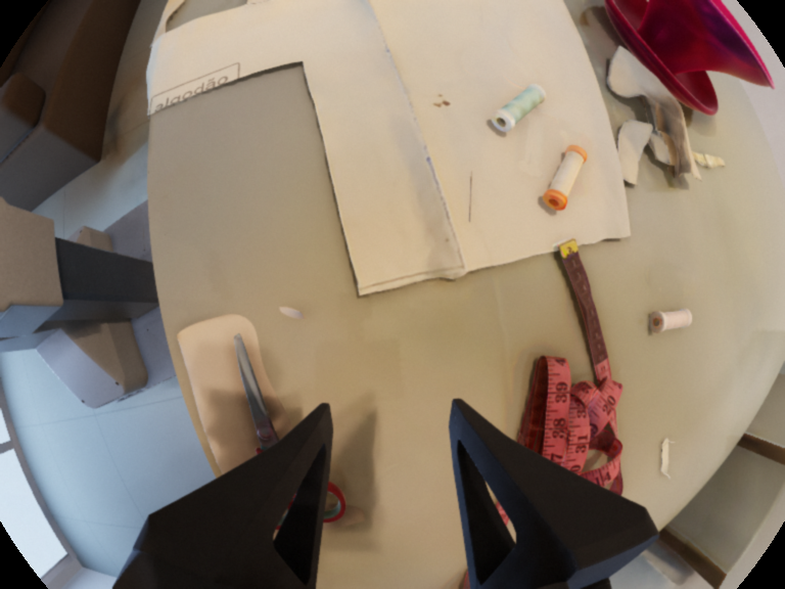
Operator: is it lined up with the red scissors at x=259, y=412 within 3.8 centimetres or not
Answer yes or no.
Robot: No.
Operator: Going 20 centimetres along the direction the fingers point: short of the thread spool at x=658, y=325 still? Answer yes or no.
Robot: No.
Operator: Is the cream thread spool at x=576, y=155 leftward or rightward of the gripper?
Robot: right
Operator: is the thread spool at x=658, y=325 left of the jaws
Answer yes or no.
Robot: No.
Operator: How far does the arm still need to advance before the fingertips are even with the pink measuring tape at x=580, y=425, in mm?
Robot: 43
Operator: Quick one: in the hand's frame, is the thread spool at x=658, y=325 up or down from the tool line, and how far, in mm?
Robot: down 23
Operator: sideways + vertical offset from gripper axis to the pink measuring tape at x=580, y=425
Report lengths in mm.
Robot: right 129, down 68
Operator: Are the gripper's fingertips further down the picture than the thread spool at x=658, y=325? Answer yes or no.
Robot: Yes.
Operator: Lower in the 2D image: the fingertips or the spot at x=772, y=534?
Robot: The spot at x=772, y=534.
